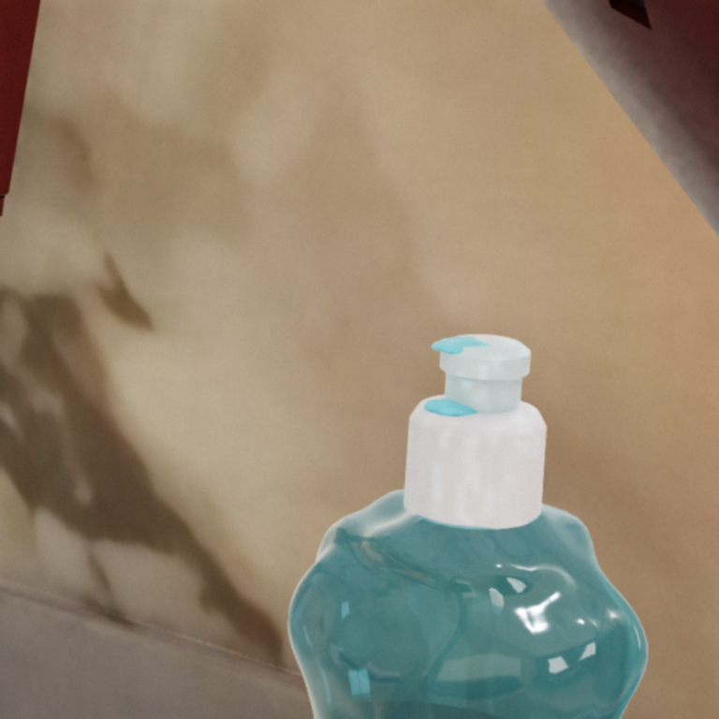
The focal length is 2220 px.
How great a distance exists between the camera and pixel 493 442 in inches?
18.90

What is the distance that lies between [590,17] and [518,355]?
1.449ft

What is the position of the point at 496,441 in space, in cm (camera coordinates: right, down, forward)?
(3.0, 1.8, 48.0)

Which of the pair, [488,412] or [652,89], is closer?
[652,89]

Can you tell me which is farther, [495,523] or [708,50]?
[495,523]

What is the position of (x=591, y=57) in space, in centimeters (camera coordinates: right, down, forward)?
(0.5, -0.6, 4.7)

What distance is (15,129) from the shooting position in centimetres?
61.0

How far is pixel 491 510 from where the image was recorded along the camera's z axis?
484mm

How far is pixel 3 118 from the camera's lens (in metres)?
0.605

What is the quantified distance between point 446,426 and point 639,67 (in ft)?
1.441

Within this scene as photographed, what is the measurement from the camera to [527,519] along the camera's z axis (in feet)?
1.605

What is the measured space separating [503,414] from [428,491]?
24 mm

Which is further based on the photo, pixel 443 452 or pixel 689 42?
pixel 443 452

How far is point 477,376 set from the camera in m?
0.483

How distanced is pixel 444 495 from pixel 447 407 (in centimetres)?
1.9

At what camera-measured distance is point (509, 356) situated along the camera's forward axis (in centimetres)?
48.4

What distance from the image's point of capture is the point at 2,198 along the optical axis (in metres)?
0.616

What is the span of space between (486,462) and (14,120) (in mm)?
197

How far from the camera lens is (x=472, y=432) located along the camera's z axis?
48.0cm

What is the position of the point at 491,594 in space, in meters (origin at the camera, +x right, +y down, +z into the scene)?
(0.028, 0.050, 0.472)
